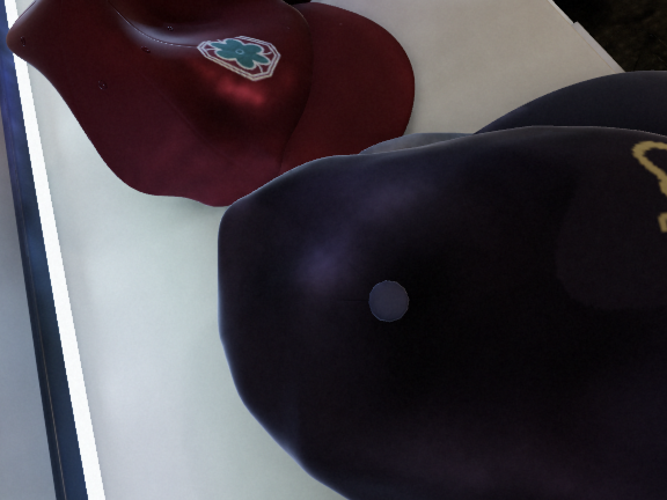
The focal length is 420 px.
Which sits closer to the camera, the spot at (x=512, y=39) or the spot at (x=625, y=206), in this frame?
=> The spot at (x=625, y=206)
Looking at this photo, what's the depth of the spot at (x=652, y=31)?
=> Roughly 1024 mm
Quick one: depth of the spot at (x=123, y=197)?
=> Roughly 331 mm
Give the depth of the spot at (x=116, y=0) relative to the camera.
=> Roughly 241 mm
Checking: how far is the spot at (x=145, y=85) from my camera right now?
=> Roughly 226 mm
Estimate the distance from the camera to the spot at (x=148, y=471).
=> Roughly 264 mm
distance from the spot at (x=148, y=471) to the spot at (x=512, y=39)?
=> Roughly 361 mm
From the spot at (x=652, y=31), how far is the spot at (x=123, y=197)?
=> Roughly 1261 mm
